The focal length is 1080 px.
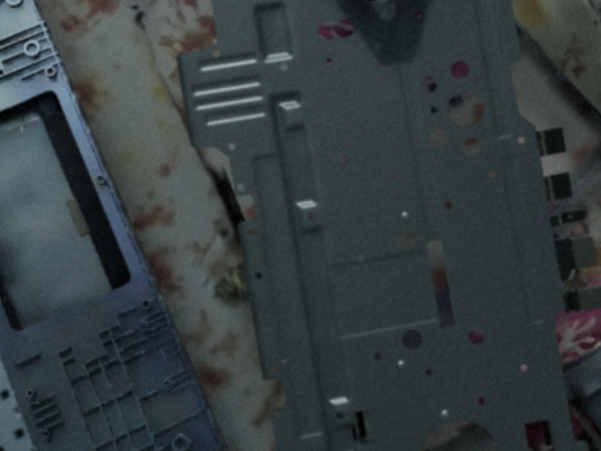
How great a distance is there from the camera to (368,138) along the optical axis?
0.42 m

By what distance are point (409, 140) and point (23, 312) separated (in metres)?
0.23

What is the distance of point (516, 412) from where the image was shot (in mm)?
424

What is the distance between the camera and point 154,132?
0.57 meters

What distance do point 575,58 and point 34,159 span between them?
29.0cm

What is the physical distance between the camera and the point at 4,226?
55.7cm

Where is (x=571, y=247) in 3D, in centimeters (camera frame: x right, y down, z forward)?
(10.7, 0.9, 42.1)

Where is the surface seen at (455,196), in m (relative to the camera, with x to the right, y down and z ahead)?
(0.061, -0.011, 0.419)

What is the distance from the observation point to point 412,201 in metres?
0.42

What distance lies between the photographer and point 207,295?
0.56m

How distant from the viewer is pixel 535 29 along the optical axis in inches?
22.69

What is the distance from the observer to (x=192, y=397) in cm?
52.7

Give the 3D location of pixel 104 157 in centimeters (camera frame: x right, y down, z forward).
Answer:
(-10.1, -3.6, 57.1)

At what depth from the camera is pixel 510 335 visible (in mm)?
423
